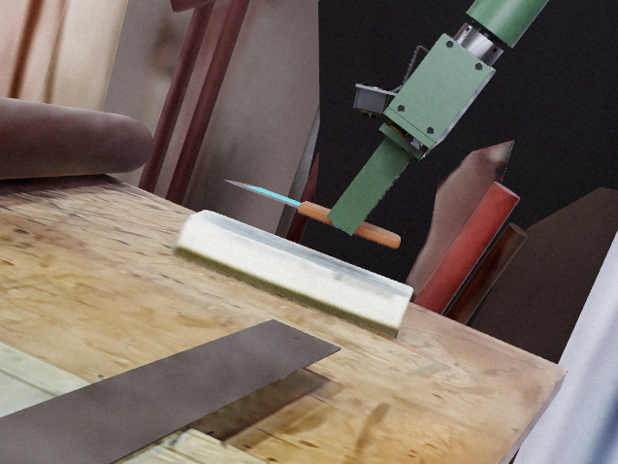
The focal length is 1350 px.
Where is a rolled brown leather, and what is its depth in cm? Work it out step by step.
Pixel: (111, 147)
Opposite edges: (67, 107), (67, 175)
Size in the image = 175 - 107 = 68 px
Real size ≈ 5.8 cm
Distance = focal length · real size / size in the image = 1350 · 5.8 / 68 = 115.1 cm
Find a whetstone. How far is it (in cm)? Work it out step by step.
Pixel: (349, 283)
Opposite edges: (180, 228), (404, 313)
Size in the image = √((404 - 180)² + (313 - 228)²) = 240 px
Real size ≈ 18.0 cm
Distance = focal length · real size / size in the image = 1350 · 18.0 / 240 = 101.2 cm
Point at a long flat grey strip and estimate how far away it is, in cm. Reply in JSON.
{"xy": [145, 399], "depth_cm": 61.6}
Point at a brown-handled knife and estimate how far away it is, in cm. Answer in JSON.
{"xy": [321, 212], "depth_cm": 102.8}
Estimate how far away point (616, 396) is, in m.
1.789
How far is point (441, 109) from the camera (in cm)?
94.3
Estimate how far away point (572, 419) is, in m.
1.816
